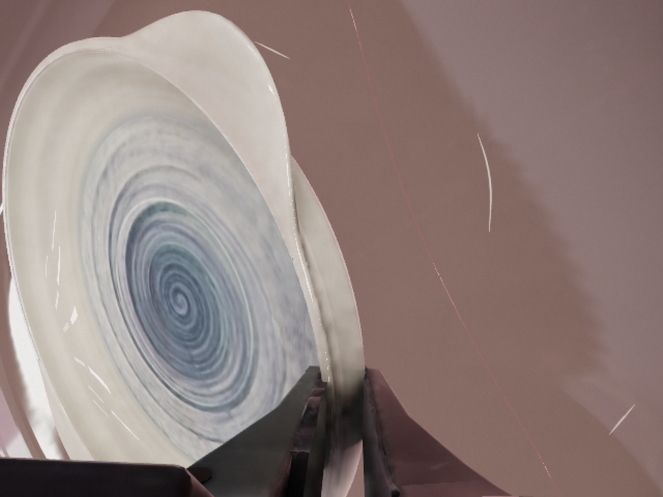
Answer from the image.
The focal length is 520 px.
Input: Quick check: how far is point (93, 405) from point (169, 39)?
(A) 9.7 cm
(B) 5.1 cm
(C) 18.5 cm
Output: C
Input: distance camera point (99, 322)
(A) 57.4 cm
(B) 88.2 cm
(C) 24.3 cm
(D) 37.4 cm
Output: C
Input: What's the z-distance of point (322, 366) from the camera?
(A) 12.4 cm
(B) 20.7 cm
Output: A
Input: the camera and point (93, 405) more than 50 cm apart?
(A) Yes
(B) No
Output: B
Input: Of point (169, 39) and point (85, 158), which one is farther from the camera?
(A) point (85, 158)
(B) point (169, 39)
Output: A
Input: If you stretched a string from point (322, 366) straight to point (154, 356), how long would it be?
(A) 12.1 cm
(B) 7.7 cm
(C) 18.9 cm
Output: A
